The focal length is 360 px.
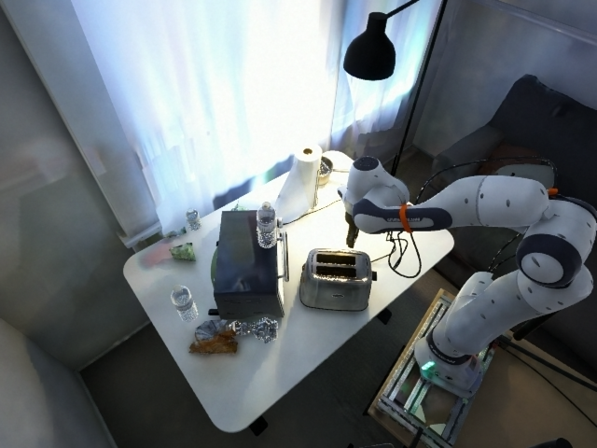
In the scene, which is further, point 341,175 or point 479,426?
point 341,175

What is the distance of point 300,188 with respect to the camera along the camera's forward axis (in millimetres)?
1539

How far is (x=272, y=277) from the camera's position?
118.9 centimetres

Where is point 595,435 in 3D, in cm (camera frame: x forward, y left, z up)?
(115.2, -94.6, -67.3)

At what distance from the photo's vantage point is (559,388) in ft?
4.069

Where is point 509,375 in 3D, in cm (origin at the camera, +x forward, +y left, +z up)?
(126.1, -73.6, -52.8)

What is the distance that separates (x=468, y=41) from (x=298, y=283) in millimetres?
2076

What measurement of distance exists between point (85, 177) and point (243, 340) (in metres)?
0.798

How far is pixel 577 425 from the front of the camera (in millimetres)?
1169

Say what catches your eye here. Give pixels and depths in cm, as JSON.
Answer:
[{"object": "green bag", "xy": [189, 255], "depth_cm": 142.3}, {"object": "water bottle", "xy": [266, 240], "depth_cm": 121.4}, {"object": "black lamp", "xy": [367, 58], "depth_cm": 124.9}, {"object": "crumpled plastic bottle", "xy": [264, 333], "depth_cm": 121.5}, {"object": "silver toaster", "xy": [336, 291], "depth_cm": 123.2}, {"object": "black toaster oven", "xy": [251, 287], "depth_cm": 116.1}]

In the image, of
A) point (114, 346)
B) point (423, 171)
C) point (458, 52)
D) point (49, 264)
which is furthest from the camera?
point (423, 171)

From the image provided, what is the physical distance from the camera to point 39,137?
3.600 feet

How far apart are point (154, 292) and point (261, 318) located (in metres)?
0.419

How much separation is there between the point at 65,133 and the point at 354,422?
1732mm

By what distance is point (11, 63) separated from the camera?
3.102 feet

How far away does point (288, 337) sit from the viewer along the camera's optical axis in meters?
1.268

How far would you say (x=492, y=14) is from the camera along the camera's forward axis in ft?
7.256

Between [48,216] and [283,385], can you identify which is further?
[48,216]
